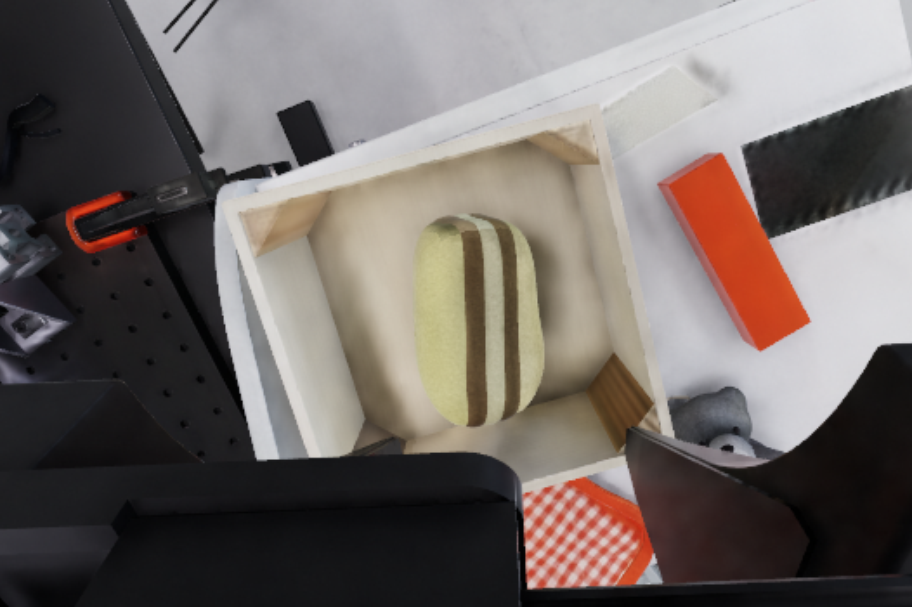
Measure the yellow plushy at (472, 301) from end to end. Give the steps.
Physical span ~ 8.3 cm
Opposite edges: (462, 213), (488, 424)
Span in pixels = sqrt((488 - 462)**2 + (424 - 213)**2) = 213 px
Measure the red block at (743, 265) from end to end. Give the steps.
Physical span ~ 9.3 cm
Opposite edges: (687, 164), (783, 338)
Span in pixels = sqrt((783 - 687)**2 + (338 - 164)**2) = 199 px
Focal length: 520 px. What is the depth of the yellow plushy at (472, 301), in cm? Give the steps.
Depth = focal length * physical span / span in pixels = 520 * 8.3 / 213 = 20.3 cm
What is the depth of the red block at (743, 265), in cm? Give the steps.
Depth = focal length * physical span / span in pixels = 520 * 9.3 / 199 = 24.3 cm
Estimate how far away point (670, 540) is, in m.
0.119
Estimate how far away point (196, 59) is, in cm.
100.0
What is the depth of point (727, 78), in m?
0.239
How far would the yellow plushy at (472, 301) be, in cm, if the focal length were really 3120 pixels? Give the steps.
Depth = focal length * physical span / span in pixels = 3120 * 8.3 / 213 = 121.6 cm
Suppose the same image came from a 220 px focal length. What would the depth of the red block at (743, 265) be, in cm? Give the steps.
Depth = focal length * physical span / span in pixels = 220 * 9.3 / 199 = 10.3 cm
